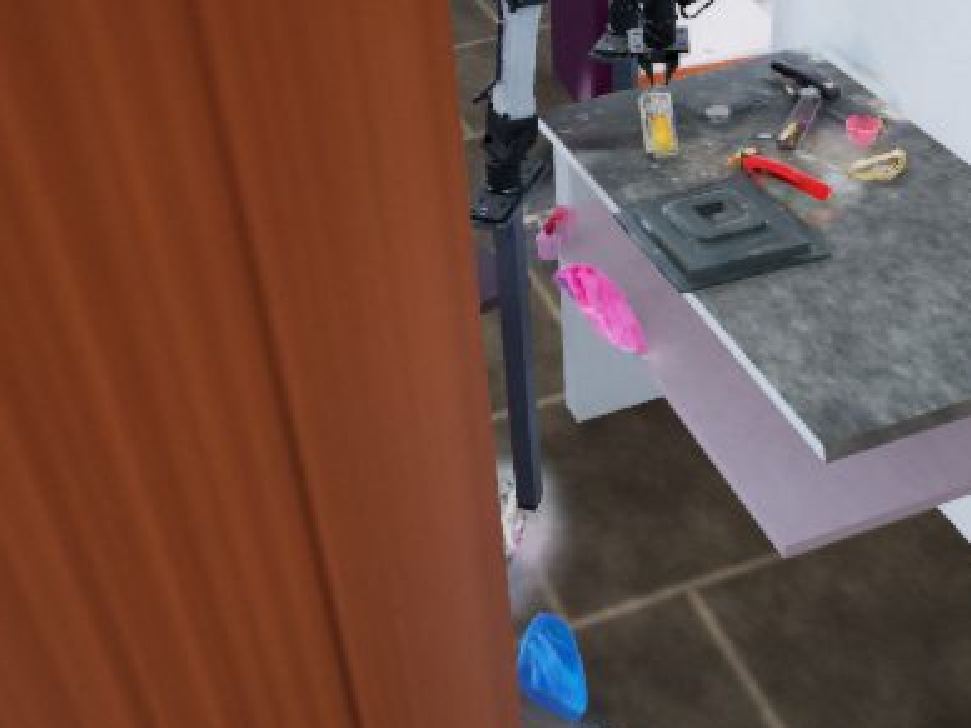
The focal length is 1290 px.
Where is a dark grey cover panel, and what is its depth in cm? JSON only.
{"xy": [701, 241], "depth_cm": 201.0}
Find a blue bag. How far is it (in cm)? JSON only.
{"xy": [556, 691], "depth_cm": 222.8}
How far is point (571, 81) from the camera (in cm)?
399.4
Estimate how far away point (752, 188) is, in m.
2.13
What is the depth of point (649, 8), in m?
2.14
